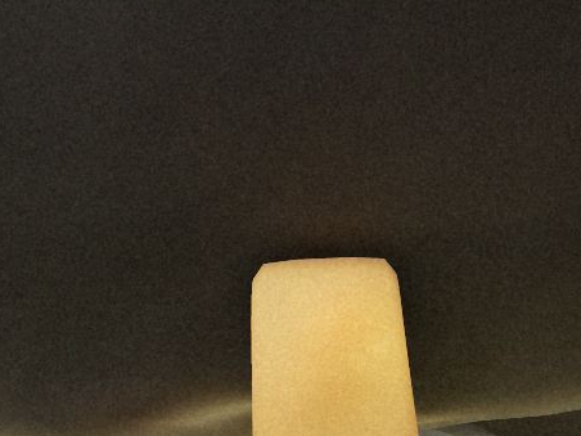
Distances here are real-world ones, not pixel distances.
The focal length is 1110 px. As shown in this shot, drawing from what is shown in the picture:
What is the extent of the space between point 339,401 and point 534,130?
3.5 centimetres

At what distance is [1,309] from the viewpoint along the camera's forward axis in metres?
0.151

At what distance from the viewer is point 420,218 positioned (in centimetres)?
12.8

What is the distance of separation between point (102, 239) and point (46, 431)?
5.6 cm

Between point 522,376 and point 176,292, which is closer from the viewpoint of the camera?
point 176,292

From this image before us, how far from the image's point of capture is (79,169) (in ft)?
0.430

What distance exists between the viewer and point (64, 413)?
0.567ft

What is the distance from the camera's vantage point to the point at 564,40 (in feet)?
0.347

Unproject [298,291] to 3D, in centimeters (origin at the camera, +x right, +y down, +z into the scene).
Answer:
(0.1, 0.8, 12.6)

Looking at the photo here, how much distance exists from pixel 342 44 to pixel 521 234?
0.038 metres

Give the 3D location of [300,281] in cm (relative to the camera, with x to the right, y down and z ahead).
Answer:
(0.1, 0.7, 12.7)

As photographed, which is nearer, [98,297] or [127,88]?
[127,88]

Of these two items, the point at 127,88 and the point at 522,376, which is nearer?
the point at 127,88

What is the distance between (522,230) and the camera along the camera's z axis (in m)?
0.131

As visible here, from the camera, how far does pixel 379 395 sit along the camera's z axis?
115 millimetres

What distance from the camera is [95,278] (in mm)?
144
